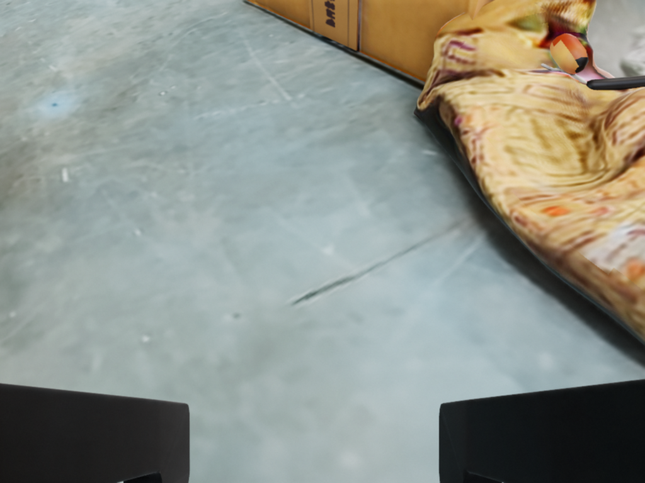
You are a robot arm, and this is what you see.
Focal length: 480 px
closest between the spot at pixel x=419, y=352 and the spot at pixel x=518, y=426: The spot at pixel x=518, y=426.
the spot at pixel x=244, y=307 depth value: 8.3 in.
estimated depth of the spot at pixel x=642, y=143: 8.1 in.
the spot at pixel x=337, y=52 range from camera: 13.1 in.
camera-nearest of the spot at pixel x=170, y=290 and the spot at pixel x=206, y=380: The spot at pixel x=206, y=380.
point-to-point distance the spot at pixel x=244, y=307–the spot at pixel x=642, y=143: 7.3 in.
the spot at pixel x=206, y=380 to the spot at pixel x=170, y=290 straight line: 1.9 in.
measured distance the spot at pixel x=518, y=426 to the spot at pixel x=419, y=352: 5.5 in.
